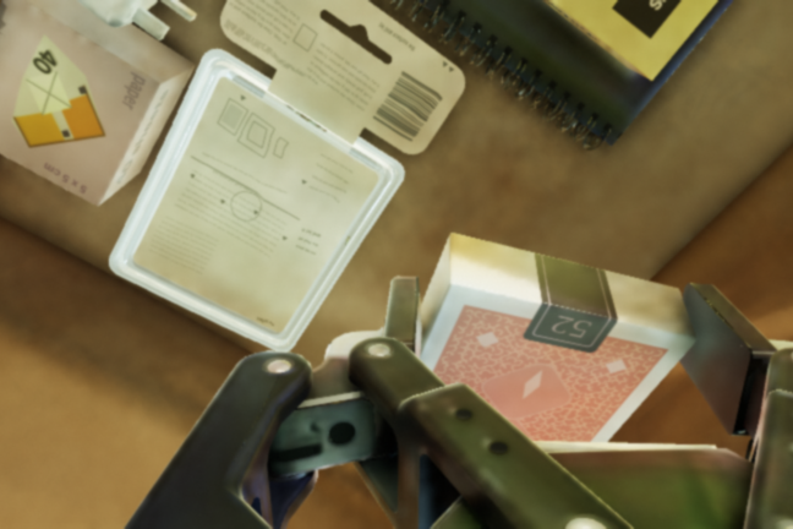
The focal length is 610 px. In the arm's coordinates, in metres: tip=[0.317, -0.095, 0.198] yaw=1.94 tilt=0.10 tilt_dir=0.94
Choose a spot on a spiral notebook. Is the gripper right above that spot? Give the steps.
Spiral notebook: pixel (557, 76)
Spot straight below the gripper: (486, 150)
Error right in the picture: about 0.029 m
Error up in the picture: about 0.038 m
Picture right, in the arm's axes = (cos(yaw), sin(yaw)) = (cos(1.94), sin(1.94)) = (-0.361, 0.933)
Picture up, in the arm's axes = (-sin(yaw), cos(yaw)) = (-0.933, -0.361)
Move = error right * picture right + error up * picture up = 0.029 * (-0.361, 0.933) + 0.038 * (-0.933, -0.361) = (-0.046, 0.013) m
Goal = tip + move = (0.317, -0.095) + (-0.046, 0.013) = (0.271, -0.082) m
Distance to move = sqrt((-0.046)^2 + 0.013^2) = 0.048 m
Lined up (within 0.02 m)? 0.048 >= 0.02, so no
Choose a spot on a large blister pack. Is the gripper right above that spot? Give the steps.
Large blister pack: pixel (260, 146)
Spot straight below the gripper: (486, 150)
Error right in the picture: about -0.104 m
Error up in the picture: about 0.008 m
Picture right, in the arm's axes = (cos(yaw), sin(yaw)) = (cos(1.94), sin(1.94)) = (-0.361, 0.933)
Picture up, in the arm's axes = (-sin(yaw), cos(yaw)) = (-0.933, -0.361)
Move = error right * picture right + error up * picture up = -0.104 * (-0.361, 0.933) + 0.008 * (-0.933, -0.361) = (0.030, -0.100) m
Goal = tip + move = (0.317, -0.095) + (0.030, -0.100) = (0.347, -0.195) m
Distance to move = sqrt(0.030^2 + (-0.100)^2) = 0.104 m
Lined up (within 0.02 m)? 0.104 >= 0.02, so no
